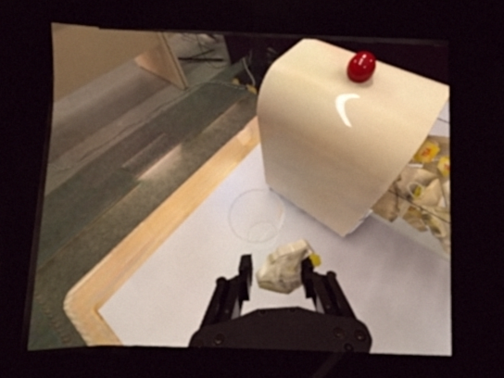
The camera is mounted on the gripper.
To bring the tool in line with the clear plastic cup at (254,210), nudge it left.
Lining the jaws up with the cream drawer cabinet at (318,98) requires a translation of 40 millimetres to the right and 124 millimetres up.
